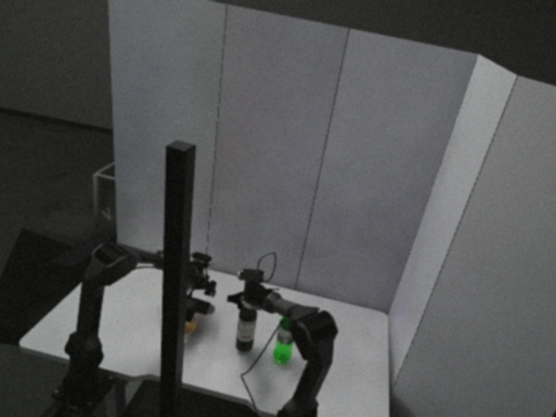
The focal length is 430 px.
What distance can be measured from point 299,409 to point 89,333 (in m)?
0.591

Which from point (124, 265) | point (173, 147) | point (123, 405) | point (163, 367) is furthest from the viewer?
point (123, 405)

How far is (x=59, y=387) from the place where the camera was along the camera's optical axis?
4.135 feet

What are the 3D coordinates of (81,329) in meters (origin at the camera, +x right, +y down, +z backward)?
(-0.516, 0.321, -1.166)

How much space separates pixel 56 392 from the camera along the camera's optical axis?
124.2cm

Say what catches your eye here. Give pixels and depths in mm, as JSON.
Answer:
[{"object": "wine bottle", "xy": [246, 342], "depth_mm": 1450}]

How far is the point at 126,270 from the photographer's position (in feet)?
3.788

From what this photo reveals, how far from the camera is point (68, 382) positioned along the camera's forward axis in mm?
1195

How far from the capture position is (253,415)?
2.120 metres

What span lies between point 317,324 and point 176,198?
44.0 cm

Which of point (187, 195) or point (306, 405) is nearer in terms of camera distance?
point (187, 195)

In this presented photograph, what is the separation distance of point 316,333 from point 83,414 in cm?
72.5

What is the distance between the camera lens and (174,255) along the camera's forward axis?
870 mm

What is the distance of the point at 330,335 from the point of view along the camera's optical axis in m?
1.019

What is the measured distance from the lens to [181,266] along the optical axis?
882mm

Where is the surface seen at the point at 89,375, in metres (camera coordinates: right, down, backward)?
(-0.517, 0.463, -1.217)

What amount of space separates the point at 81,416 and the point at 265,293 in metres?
0.617

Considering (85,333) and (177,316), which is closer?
(177,316)
